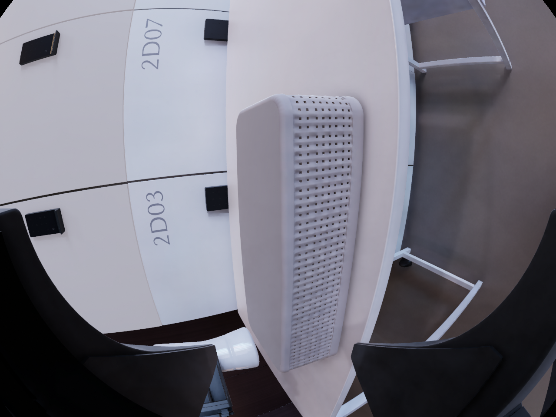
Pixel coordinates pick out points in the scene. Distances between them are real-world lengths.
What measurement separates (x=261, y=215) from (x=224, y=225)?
1.246ft

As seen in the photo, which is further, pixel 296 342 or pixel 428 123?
pixel 428 123

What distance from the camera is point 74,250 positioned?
0.367 meters

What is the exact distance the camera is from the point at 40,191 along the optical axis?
304 mm

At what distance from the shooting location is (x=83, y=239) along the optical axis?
37.5cm

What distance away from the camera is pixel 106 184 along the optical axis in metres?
0.380

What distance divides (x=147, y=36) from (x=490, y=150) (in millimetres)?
1004

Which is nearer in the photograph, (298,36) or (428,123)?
(298,36)

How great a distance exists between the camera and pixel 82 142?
33.3cm

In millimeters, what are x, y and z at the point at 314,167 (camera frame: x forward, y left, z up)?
(134, -21, 24)

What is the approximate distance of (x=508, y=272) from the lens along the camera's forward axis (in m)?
0.489

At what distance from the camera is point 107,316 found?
0.431 m

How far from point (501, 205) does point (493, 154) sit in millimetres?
170

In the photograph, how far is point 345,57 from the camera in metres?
0.143

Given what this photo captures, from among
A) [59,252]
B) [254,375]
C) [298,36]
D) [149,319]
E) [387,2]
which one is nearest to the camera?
[387,2]

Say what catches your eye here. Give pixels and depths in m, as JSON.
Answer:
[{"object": "grey plastic basket", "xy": [256, 164], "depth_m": 0.161}]

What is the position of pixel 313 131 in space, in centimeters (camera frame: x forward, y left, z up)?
(12.8, -2.0, 4.4)

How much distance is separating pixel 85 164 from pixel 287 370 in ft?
1.606
